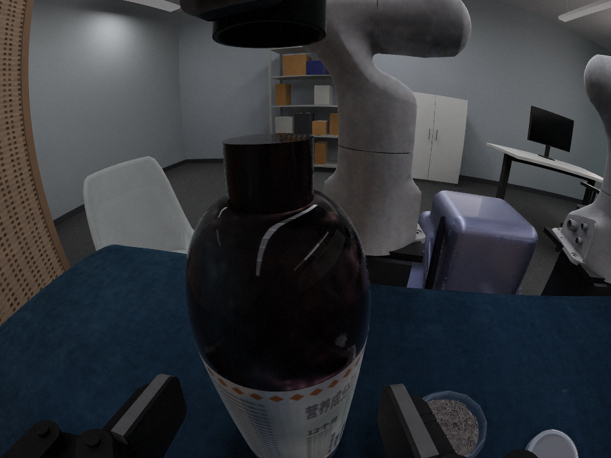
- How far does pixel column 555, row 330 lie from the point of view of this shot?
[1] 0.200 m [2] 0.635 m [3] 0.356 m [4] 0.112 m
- 1
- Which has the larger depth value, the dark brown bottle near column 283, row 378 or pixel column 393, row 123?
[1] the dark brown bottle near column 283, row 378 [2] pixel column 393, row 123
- 2
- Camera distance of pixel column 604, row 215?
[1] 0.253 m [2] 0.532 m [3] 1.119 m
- 1
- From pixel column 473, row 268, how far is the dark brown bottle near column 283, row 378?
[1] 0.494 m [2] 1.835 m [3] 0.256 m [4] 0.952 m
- 1
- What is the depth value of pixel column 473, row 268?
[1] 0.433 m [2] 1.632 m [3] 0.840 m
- 1
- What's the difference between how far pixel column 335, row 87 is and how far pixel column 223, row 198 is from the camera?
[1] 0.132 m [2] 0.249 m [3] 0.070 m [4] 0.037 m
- 2
